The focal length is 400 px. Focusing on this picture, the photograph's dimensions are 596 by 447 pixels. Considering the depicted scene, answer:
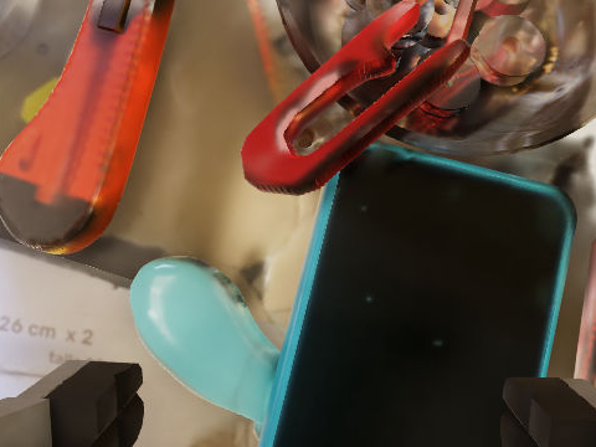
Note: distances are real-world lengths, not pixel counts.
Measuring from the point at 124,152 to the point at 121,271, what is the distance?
4.3 centimetres

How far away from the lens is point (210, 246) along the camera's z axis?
14.5cm

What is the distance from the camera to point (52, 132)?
0.457 ft

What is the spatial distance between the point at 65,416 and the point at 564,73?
6.51 inches

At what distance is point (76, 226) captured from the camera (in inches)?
5.31

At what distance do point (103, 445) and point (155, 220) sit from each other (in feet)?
0.281

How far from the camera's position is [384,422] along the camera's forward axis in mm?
114

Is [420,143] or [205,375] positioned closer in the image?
[420,143]

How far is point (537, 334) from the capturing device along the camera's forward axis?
0.388 ft

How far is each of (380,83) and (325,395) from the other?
0.104 m

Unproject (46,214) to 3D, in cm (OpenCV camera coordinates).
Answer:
(-8.4, -0.3, 13.6)

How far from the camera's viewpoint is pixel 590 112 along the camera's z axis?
10.7 centimetres

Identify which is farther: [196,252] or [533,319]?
[196,252]

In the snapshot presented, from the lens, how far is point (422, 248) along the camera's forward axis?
118 millimetres

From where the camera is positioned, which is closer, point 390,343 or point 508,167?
point 390,343

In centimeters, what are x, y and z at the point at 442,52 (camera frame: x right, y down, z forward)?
(3.7, -4.4, 10.0)

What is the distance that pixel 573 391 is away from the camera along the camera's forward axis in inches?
2.90
